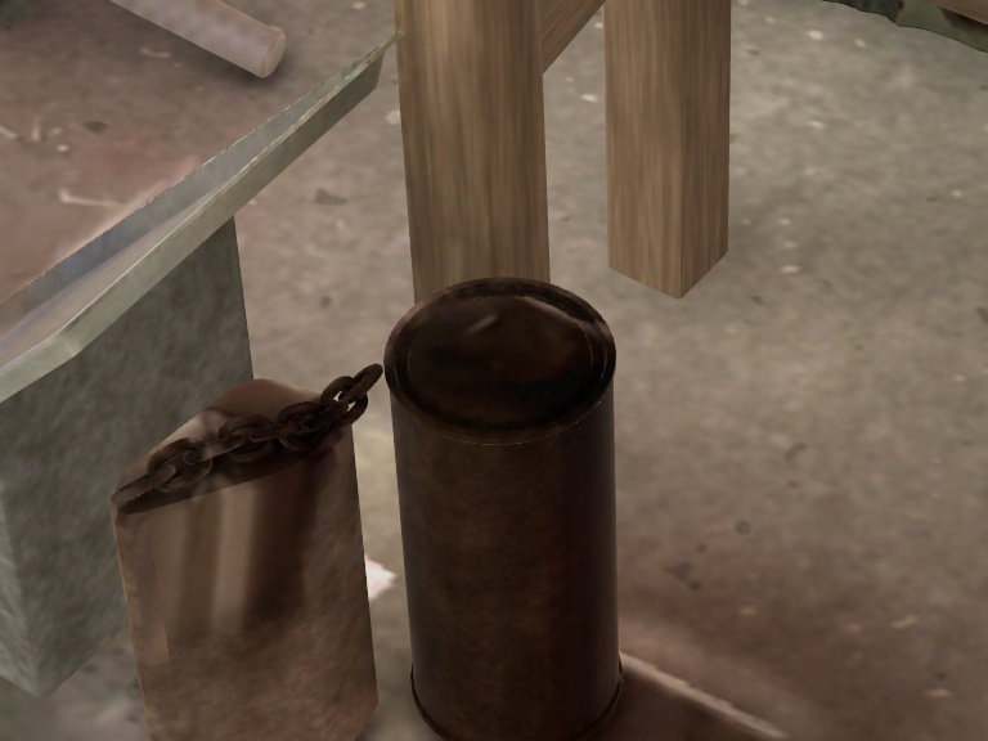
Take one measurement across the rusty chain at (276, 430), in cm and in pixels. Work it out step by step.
Actual span ≈ 11.6 cm
Opposite edges: (112, 494), (367, 395)
Span in the image = sqrt((367 - 112)^2 + (494 - 395)^2) = 274 px
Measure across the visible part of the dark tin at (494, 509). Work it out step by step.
Actual span ≈ 9.5 cm
Opposite edges: (400, 511), (616, 507)
Span in the image = sqrt((616 - 400)^2 + (511 - 507)^2) = 216 px
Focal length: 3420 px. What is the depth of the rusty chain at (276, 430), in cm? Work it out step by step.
Depth = focal length * actual span / span in the image = 3420 * 11.6 / 274 = 144.8 cm
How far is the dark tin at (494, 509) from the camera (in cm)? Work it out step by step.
Depth = focal length * actual span / span in the image = 3420 * 9.5 / 216 = 150.4 cm
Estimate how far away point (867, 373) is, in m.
1.751
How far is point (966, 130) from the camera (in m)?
1.885
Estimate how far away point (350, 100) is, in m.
1.457
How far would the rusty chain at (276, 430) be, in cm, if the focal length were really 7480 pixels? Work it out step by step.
Depth = focal length * actual span / span in the image = 7480 * 11.6 / 274 = 316.7 cm
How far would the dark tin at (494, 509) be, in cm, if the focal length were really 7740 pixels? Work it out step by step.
Depth = focal length * actual span / span in the image = 7740 * 9.5 / 216 = 340.4 cm
